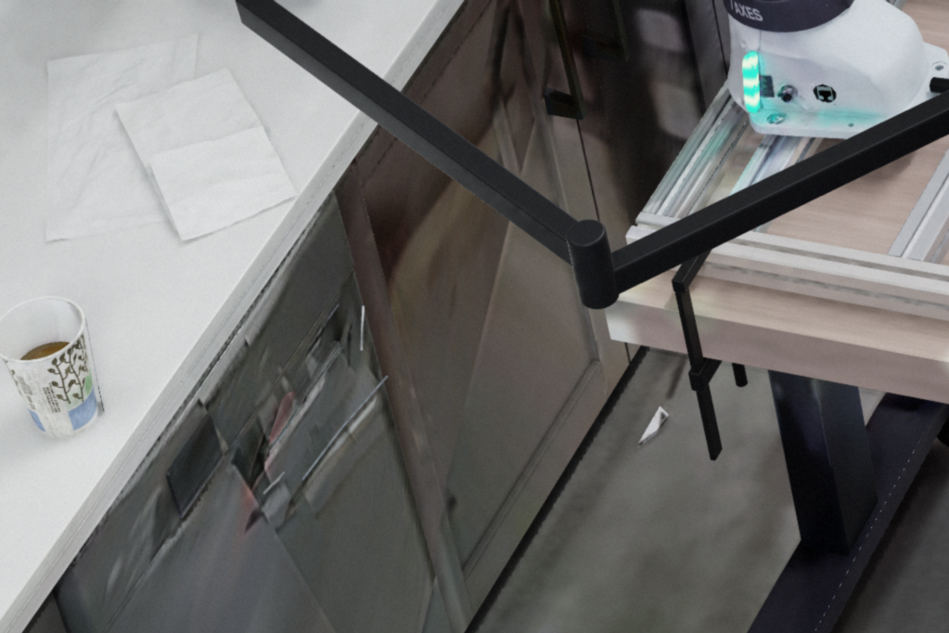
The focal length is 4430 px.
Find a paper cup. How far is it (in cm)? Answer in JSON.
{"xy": [57, 393], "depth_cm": 411.7}
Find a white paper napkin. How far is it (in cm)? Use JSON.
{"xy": [187, 187], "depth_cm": 437.8}
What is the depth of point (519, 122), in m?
4.832
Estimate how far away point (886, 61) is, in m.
4.311
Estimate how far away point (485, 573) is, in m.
4.945
